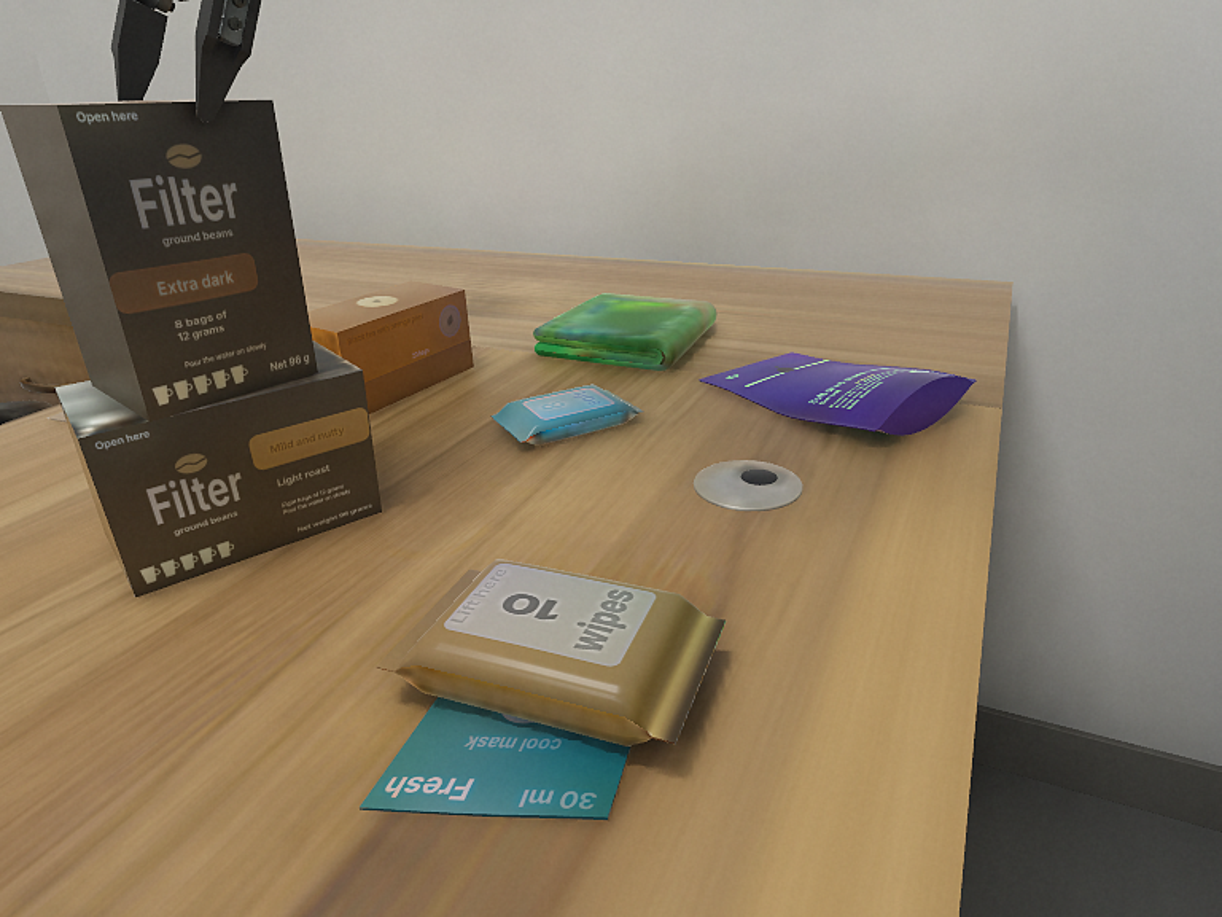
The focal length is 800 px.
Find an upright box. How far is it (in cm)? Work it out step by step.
Location: (110, 191)
Opposite edges: (135, 100), (187, 410)
Size in pixels = √((187 − 135)² + (410 − 100)²) = 314 px
Real size ≈ 14.5 cm
Depth = focal length × real size / size in pixels = 800 × 14.5 / 314 = 36.9 cm
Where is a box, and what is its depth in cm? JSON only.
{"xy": [285, 475], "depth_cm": 45.4}
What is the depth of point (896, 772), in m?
0.30
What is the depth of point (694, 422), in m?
0.62
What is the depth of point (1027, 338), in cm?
102.2
